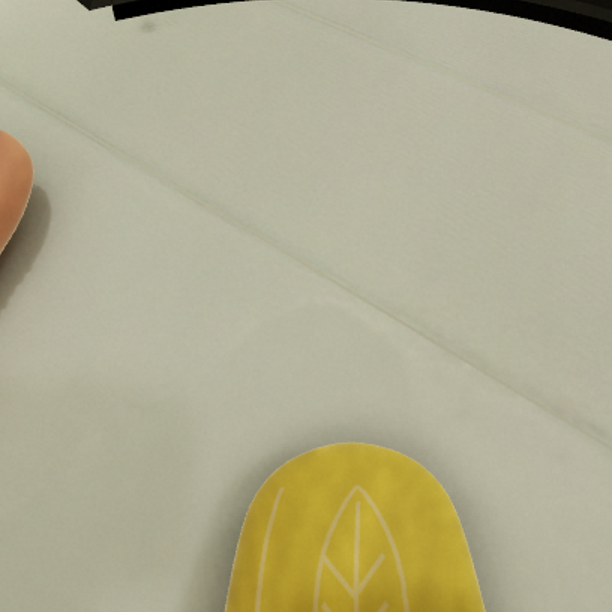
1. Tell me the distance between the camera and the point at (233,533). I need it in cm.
9.2
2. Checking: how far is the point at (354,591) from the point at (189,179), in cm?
13.4
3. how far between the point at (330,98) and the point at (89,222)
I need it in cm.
9.2
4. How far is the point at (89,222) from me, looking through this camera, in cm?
15.1
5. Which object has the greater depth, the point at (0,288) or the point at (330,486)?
point at (0,288)
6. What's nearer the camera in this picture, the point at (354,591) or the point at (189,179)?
point at (354,591)
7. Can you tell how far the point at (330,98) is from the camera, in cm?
18.3
